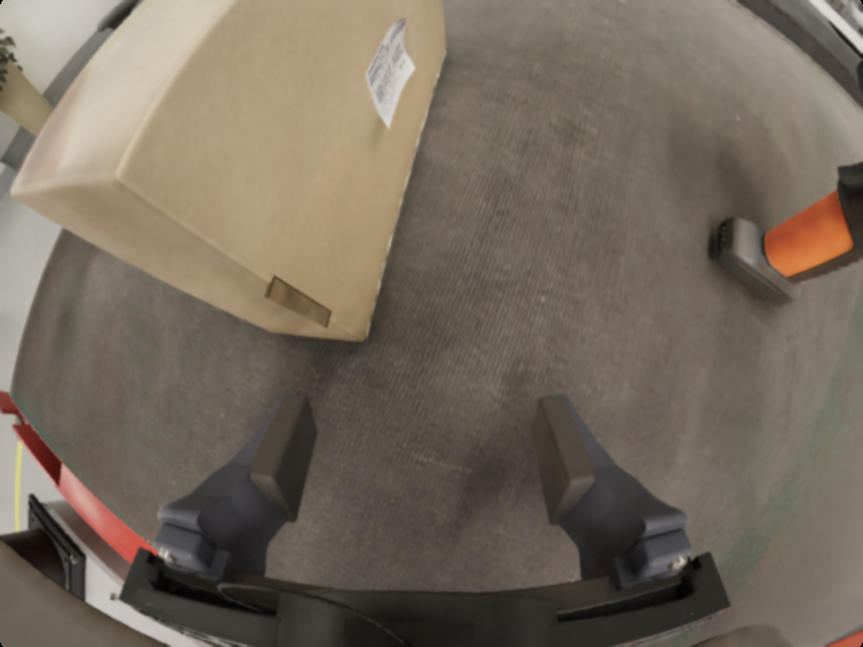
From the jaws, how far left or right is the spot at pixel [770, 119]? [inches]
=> right by 14.1
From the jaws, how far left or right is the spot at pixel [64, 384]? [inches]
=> left by 10.9
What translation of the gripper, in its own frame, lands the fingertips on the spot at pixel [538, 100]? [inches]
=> right by 3.1 / up by 4.7 / forward by 6.6
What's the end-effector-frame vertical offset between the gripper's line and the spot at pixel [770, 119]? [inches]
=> up by 6.5
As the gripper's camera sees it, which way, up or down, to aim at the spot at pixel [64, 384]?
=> down
